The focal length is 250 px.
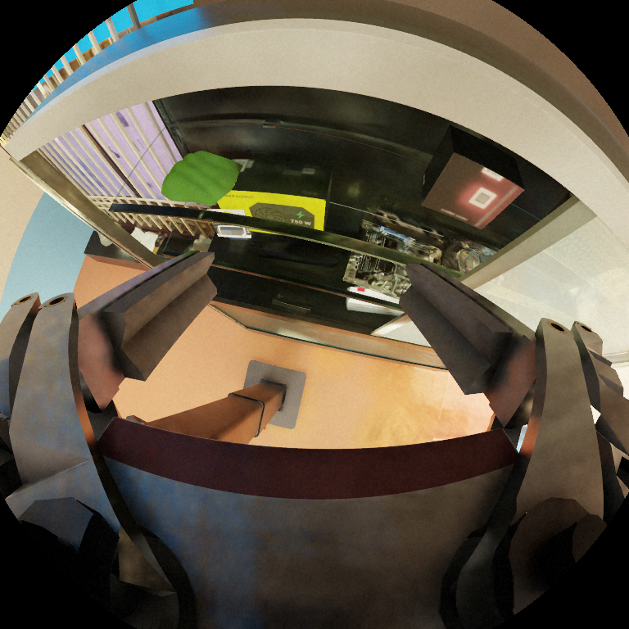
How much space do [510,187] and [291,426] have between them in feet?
5.68

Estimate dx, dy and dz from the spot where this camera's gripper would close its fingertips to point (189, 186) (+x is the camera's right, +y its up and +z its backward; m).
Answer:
(-0.209, 0.194, -0.227)

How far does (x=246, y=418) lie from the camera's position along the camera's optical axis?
0.68 metres

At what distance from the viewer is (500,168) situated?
0.801 ft

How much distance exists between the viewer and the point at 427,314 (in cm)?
8.6

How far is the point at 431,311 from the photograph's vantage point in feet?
0.28

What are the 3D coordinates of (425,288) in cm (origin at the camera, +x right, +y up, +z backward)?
(4.1, 1.0, -8.6)

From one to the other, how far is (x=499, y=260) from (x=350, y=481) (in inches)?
11.62

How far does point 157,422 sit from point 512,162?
2.582 ft

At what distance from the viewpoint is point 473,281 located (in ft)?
0.93

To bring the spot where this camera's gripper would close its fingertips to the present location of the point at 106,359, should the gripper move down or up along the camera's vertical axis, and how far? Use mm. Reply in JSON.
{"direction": "down", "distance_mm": 34}

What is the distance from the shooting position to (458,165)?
0.26m

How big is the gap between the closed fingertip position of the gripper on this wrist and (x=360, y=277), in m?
0.51

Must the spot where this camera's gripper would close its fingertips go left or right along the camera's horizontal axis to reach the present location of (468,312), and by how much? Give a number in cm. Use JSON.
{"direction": "right", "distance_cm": 4.3}

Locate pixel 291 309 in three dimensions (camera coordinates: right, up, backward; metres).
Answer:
(-0.079, 0.018, -0.839)

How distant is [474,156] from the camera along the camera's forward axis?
245 millimetres

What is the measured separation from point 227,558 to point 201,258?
0.09 m

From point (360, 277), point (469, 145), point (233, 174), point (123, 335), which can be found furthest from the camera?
point (360, 277)

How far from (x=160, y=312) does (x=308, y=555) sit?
74 millimetres

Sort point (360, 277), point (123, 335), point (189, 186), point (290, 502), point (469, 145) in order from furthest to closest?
1. point (360, 277)
2. point (189, 186)
3. point (469, 145)
4. point (123, 335)
5. point (290, 502)

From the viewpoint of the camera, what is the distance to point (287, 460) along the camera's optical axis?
0.062 feet

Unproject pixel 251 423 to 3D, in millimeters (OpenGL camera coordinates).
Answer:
(-212, -368, -771)

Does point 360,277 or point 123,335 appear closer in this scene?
point 123,335

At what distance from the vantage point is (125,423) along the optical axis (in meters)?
0.02

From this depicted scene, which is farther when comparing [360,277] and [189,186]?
[360,277]

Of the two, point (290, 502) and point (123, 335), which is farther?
point (123, 335)
